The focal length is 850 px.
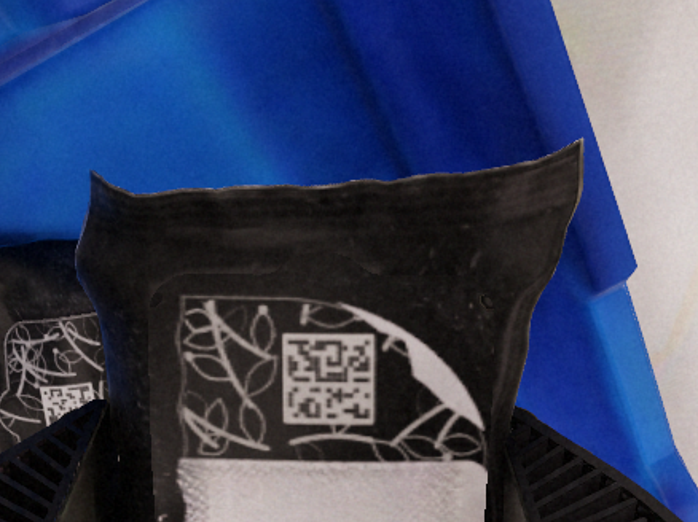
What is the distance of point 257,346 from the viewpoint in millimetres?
131

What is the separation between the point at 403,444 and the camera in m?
0.134

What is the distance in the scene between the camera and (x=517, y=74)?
0.163 metres

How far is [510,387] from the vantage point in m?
0.137

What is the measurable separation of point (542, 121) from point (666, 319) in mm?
174

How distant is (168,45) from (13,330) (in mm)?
86

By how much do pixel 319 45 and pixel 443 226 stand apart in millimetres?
113

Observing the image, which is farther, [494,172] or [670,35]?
[670,35]

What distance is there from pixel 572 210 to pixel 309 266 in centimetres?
4.4

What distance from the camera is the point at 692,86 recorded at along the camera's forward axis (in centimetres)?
26.9

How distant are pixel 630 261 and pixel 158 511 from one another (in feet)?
0.385

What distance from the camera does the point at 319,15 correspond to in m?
0.226

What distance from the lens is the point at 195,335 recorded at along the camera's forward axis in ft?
0.430

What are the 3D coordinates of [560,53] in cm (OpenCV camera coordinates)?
(3.9, -3.9, 16.2)

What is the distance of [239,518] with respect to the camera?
136 millimetres

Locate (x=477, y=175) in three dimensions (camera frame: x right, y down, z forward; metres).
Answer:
(0.019, -0.013, 0.130)

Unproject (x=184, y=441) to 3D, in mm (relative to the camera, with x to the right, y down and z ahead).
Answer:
(-26, 29, 133)

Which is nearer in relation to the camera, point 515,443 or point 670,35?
point 515,443

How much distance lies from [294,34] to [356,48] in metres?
0.017

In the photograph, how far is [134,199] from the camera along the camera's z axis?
12.8cm

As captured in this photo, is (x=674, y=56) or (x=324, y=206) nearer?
(x=324, y=206)
